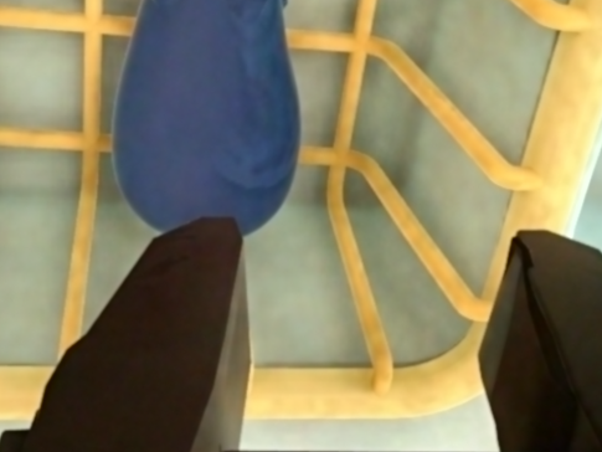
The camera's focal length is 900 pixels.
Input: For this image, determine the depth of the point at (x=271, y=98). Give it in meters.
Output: 0.15 m
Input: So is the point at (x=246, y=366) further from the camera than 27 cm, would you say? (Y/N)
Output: N
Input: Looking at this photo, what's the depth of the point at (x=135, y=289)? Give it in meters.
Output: 0.11 m
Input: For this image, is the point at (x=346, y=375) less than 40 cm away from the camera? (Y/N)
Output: Y
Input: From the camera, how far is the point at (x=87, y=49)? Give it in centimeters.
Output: 17 cm
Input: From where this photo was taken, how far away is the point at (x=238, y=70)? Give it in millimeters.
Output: 148 mm
